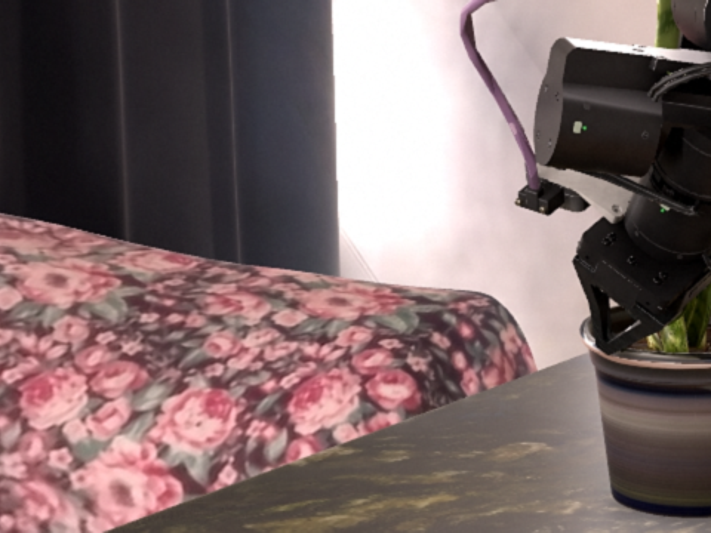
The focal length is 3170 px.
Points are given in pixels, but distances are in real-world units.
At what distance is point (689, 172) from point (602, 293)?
0.131 metres

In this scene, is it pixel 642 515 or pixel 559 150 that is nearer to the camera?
pixel 559 150

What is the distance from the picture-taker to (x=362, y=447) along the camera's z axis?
2120 millimetres

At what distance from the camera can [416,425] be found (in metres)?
2.171

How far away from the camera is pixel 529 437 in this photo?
7.016ft

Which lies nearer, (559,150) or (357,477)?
(559,150)

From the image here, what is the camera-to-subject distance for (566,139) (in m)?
1.754

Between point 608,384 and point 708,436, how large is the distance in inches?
2.81

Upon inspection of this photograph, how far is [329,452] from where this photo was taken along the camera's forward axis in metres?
2.111

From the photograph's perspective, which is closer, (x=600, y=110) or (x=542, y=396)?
(x=600, y=110)

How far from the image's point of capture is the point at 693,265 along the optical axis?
1842 mm

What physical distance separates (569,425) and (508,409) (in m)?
0.059

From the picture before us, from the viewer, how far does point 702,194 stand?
5.884 feet

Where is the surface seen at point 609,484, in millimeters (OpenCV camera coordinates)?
(163, 140, 2030)

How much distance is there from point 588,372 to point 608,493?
0.298m

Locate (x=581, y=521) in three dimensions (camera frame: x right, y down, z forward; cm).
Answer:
(13.9, 15.8, 195.5)

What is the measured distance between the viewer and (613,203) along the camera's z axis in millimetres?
1851
